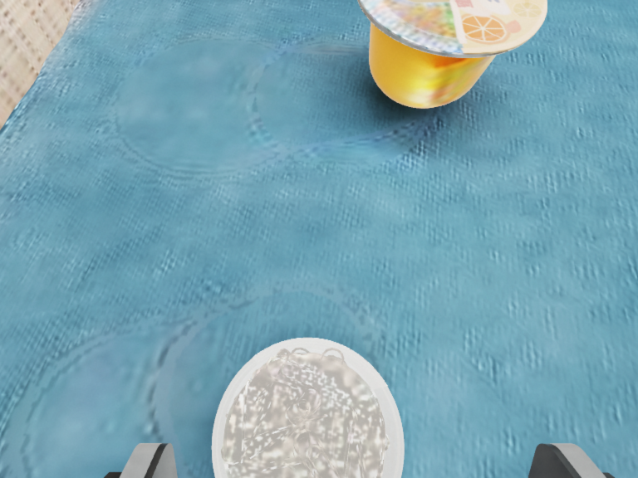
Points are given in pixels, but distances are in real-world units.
Measure how far point (432, 67) and point (375, 46) are from each other.
Answer: Approx. 3.5 centimeters
What's the distance between point (444, 0) and point (396, 47)?
Answer: Approx. 2.9 centimeters
Is point (478, 41) nearer the camera than point (375, 46), or is it the reverse?
Answer: Point (478, 41)
How do point (396, 47) and point (572, 477) compare, which is closer to the camera?
Answer: Point (572, 477)
closer one? point (570, 454) / point (432, 67)
Answer: Point (570, 454)
Please compute the straight-line distance between point (478, 41) and point (570, 454).
Answer: Approx. 15.6 centimeters
the depth at point (444, 0)?
Answer: Approx. 17.1 centimeters
